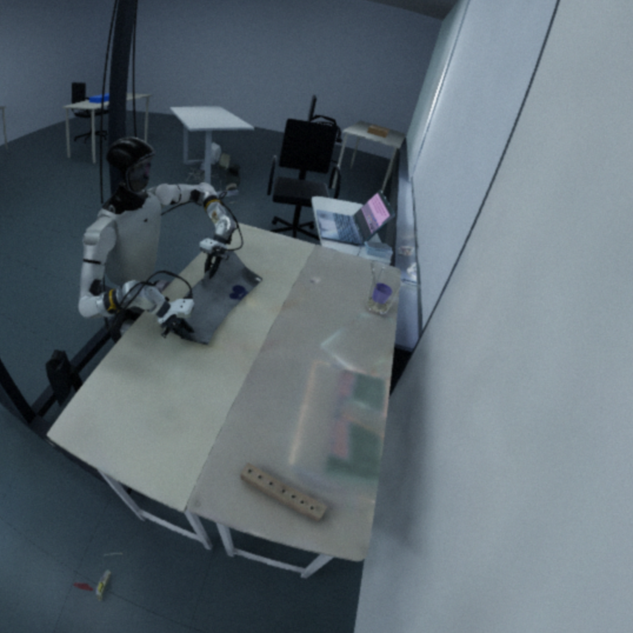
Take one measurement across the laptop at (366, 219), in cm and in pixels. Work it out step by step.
True span: about 41.7 cm
Opposite edges: (320, 234), (392, 211)
Span in the image = sqrt((392 - 320)^2 + (234 - 211)^2) = 76 px
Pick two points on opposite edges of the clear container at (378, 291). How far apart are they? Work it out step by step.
True span: about 15.2 cm
Opposite edges: (369, 309), (390, 271)
Span in the image = sqrt((390 - 369)^2 + (309 - 271)^2) = 43 px
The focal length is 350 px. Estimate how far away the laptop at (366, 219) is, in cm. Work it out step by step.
Distance = focal length * true span / span in the image = 350 * 41.7 / 76 = 192.0 cm
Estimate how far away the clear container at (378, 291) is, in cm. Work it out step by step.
Distance = focal length * true span / span in the image = 350 * 15.2 / 43 = 123.7 cm
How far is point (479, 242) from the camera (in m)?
1.084
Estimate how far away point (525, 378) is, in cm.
62.0
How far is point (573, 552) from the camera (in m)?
0.322
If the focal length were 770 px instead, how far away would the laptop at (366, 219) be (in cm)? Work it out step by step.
Distance = focal length * true span / span in the image = 770 * 41.7 / 76 = 422.5 cm
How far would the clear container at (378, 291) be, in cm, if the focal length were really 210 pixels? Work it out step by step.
Distance = focal length * true span / span in the image = 210 * 15.2 / 43 = 74.2 cm
